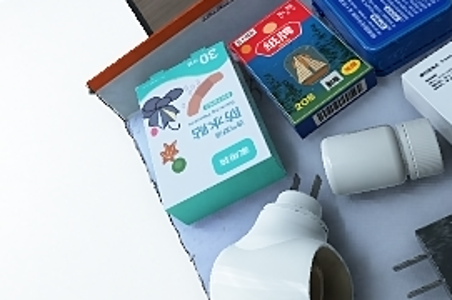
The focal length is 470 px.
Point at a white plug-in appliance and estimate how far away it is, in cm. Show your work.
Location: (289, 245)
Opposite edges: (215, 261), (344, 261)
Span in the image = 344 - 215 = 129 px
Physical span ~ 5.9 cm
Distance from the camera = focal length * physical span / span in the image = 470 * 5.9 / 129 = 21.5 cm
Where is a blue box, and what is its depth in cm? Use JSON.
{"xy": [399, 5], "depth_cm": 26.4}
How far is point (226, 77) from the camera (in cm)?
28.4
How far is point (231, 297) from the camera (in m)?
0.203
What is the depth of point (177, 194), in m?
0.253
